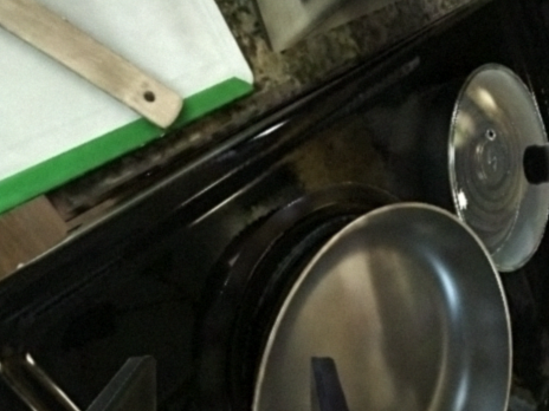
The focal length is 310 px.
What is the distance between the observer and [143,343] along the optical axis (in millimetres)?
168

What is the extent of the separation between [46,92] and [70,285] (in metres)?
0.117

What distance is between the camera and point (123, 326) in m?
0.164

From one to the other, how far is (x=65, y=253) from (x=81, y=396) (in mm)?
71

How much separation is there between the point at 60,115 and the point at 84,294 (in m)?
0.109

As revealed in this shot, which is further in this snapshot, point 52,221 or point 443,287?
point 52,221

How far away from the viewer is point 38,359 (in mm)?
147

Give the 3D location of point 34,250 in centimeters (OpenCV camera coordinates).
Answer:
(-66.3, 12.4, 87.8)

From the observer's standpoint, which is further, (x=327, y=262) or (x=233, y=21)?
(x=233, y=21)

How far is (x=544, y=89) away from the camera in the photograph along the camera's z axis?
1.249 ft

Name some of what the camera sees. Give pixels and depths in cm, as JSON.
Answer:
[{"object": "clear glass pot lid", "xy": [491, 199], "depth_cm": 26.2}]

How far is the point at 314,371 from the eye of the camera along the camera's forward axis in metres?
0.077

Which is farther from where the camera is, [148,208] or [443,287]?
[443,287]

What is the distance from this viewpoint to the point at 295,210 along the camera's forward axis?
0.209m

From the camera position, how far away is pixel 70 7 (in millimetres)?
188

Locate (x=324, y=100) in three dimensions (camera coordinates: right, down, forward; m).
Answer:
(0.037, -0.076, 0.217)

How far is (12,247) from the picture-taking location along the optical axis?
33.66 inches

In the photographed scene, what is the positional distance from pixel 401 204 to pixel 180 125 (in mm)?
159
